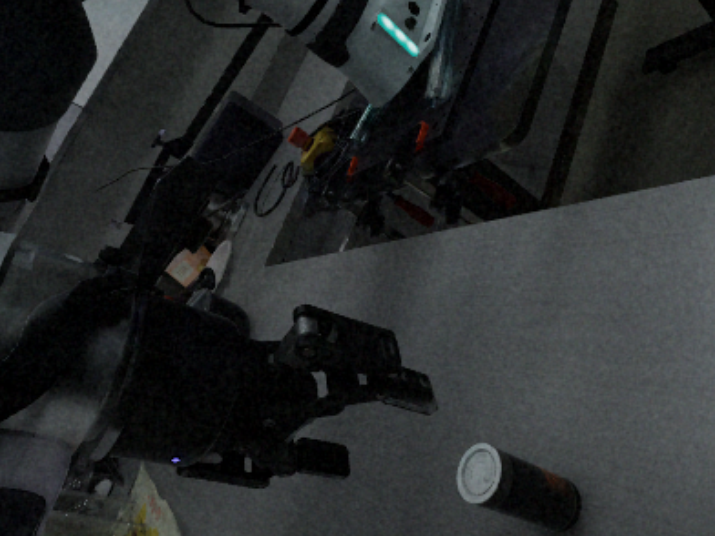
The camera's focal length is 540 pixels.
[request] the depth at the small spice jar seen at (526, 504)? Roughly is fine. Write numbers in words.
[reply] Thirty-five centimetres
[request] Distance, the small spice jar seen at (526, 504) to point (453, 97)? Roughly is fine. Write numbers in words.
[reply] Fifty-six centimetres
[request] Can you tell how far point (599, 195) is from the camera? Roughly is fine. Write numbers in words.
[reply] One hundred seventy-seven centimetres
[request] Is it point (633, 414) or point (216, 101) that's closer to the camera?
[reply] Point (633, 414)
